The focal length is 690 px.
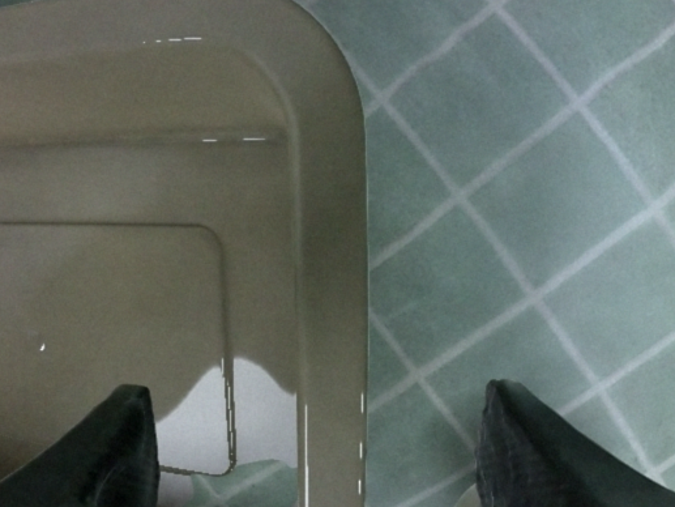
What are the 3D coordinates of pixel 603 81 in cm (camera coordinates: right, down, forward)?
(8.2, -5.2, 19.6)

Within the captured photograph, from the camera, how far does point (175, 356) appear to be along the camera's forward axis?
0.245m

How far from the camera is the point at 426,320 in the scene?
225 mm

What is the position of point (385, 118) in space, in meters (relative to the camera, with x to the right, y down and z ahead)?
(0.016, -0.043, 0.215)

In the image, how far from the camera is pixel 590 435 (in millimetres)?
219

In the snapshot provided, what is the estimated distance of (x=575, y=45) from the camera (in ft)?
0.645

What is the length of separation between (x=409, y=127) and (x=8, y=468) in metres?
0.233

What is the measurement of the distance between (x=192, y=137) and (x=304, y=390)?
4.68 inches

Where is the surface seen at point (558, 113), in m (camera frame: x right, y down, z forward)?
(0.068, -0.043, 0.201)

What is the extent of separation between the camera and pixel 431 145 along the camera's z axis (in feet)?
0.701

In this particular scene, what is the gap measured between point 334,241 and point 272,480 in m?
0.145

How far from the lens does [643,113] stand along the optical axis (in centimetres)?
19.5

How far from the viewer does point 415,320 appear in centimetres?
22.6

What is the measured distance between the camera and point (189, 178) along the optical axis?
232mm

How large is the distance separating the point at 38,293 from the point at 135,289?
4.6 centimetres

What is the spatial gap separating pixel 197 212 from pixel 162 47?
0.104 m

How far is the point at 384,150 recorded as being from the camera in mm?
218

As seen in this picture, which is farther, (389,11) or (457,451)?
(457,451)
